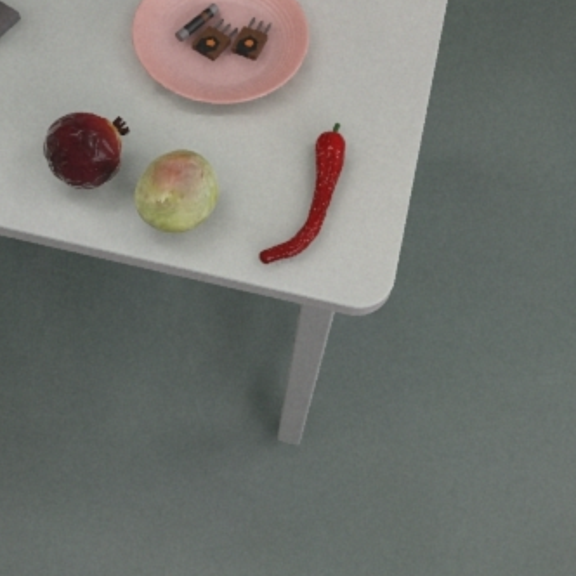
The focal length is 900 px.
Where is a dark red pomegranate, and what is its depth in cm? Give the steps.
Position in the image: (73, 144)
Endpoints: (43, 145), (121, 155)
Size in the image = √((121 − 43)² + (155 − 145)²) = 79 px
True size ≈ 7.3 cm
Depth = focal length × true size / size in the image = 900 × 7.3 / 79 = 83.2 cm
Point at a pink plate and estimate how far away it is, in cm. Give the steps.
Position in the image: (172, 58)
Endpoints: (131, 34), (308, 34)
Size in the image = 308 − 131 = 177 px
True size ≈ 19.3 cm
Depth = focal length × true size / size in the image = 900 × 19.3 / 177 = 98.1 cm
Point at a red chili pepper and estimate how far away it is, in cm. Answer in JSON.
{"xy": [325, 172], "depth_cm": 92.9}
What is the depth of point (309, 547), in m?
1.47
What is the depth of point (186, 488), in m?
1.49
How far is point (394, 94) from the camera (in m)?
1.01
